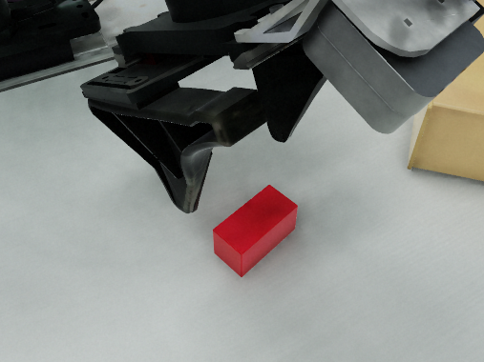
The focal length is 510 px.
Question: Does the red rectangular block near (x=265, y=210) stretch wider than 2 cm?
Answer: yep

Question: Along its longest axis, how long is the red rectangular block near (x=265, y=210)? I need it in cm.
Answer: about 5.6 cm

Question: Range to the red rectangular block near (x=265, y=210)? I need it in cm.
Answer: about 31.7 cm

